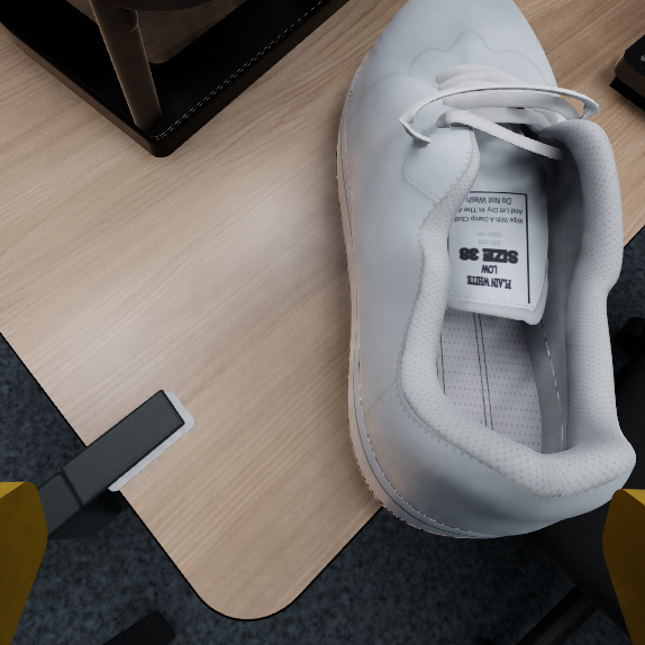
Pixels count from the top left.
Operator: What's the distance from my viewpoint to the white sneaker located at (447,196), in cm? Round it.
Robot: 16 cm.
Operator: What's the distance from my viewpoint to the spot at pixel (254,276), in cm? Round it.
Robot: 26 cm.
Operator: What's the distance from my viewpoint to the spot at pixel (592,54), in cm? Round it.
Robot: 32 cm.
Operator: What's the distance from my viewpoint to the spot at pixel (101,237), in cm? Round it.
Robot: 26 cm.
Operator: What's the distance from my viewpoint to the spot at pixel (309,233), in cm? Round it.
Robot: 27 cm.
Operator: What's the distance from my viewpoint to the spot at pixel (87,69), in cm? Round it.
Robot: 28 cm.
